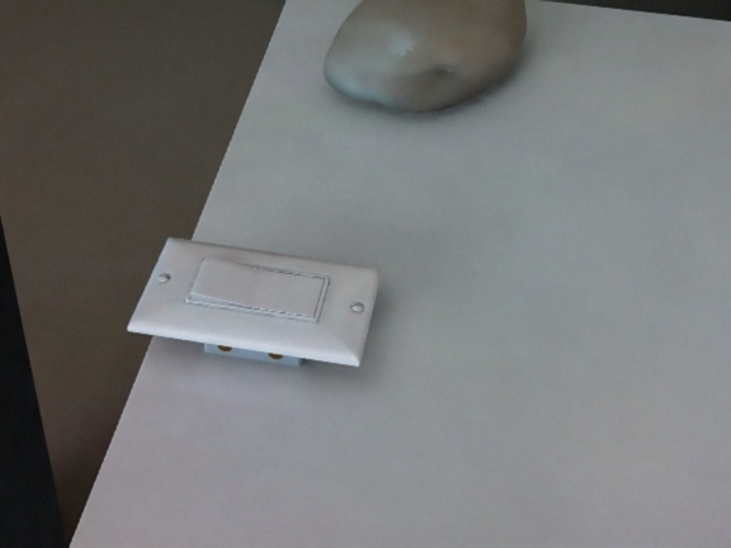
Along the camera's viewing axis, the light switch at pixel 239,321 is 563 mm out.
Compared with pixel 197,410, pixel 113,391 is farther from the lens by 1012 mm.
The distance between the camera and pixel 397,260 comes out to 653 mm.
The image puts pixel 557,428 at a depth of 566 mm.
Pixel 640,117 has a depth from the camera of 776 mm.
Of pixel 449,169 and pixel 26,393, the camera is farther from pixel 26,393.
